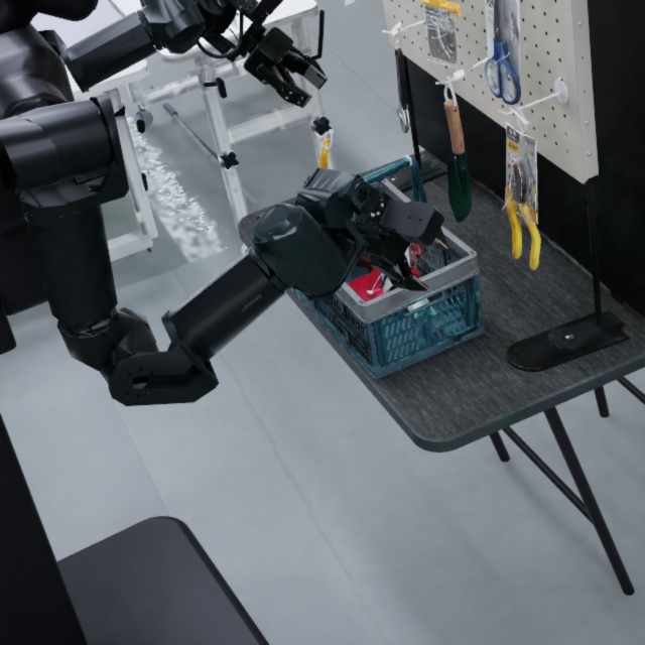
* **the black handled wrench at [405, 123] vs the scraper at [444, 11] farther:** the black handled wrench
* **the blue handled scissors at [500, 35] observed depth:** 1.70 metres
* **farther from camera (the green garden trowel at [461, 204] vs the surface at [416, 106]):** the surface at [416, 106]
* **farther from camera (the surface at [33, 294] vs the surface at [82, 599]):** the surface at [82, 599]
* **the surface at [610, 245] to the surface at [7, 301] depth separation:** 0.26 metres
* **farther target (the surface at [5, 47], the yellow handled pliers at [526, 211]):** the yellow handled pliers at [526, 211]
* **the surface at [12, 599] depth value:** 1.99 metres
